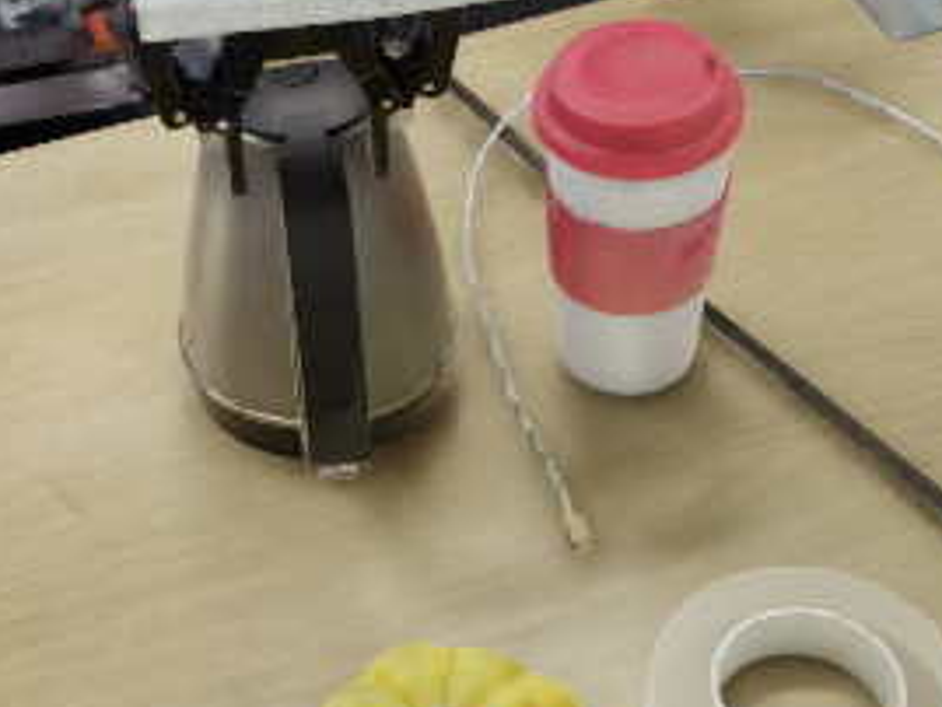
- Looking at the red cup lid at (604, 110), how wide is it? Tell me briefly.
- The red cup lid at (604, 110) is roughly 94 millimetres across.
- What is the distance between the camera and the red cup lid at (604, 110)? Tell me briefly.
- From the viewpoint of this photo, the red cup lid at (604, 110) is 916 millimetres away.
